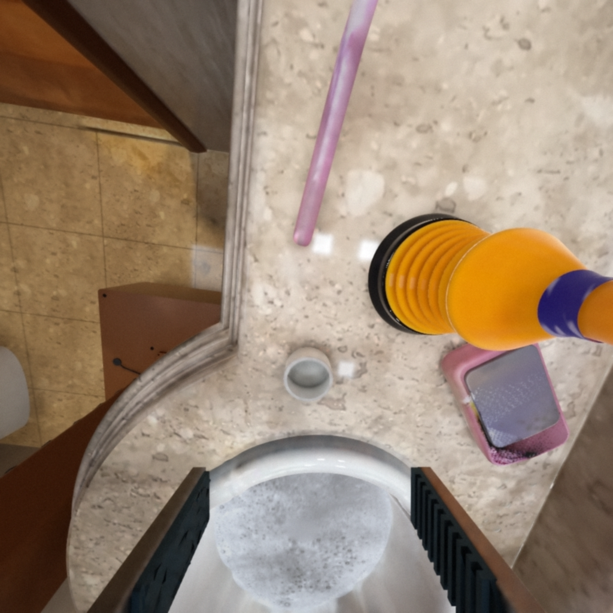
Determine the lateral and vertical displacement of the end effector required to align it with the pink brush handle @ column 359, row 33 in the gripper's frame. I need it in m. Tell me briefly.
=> Go 0.026 m right and 0.229 m up.
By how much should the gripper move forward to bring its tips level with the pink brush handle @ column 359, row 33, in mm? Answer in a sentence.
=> The forward offset of the pink brush handle @ column 359, row 33 from the gripper's fingertips along the gripper's axis is 25 mm.
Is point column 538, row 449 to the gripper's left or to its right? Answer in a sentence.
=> With respect to the fingers, point column 538, row 449 is located on the right.
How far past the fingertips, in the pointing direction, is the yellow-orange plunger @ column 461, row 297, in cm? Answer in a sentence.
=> For the fingertips to be even with the yellow-orange plunger @ column 461, row 297, the arm must advance 0.8 cm.
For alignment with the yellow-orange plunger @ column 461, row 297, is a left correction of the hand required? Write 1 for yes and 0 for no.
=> 0
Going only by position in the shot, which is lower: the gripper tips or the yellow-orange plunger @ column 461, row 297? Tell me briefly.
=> The gripper tips are lower in the shot.
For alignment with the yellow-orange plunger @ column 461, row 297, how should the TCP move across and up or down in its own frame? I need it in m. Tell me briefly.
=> It's 0.071 m right and 0.087 m up.
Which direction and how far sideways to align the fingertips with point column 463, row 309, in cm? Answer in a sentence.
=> The left-right offset of point column 463, row 309 with respect to the end effector is 7.3 cm right.
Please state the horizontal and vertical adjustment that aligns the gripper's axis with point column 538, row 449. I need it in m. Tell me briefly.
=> You'd move 0.201 m right and 0.043 m down.
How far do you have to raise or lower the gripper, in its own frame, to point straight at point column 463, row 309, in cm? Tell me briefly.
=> Move the gripper 8.1 cm up.
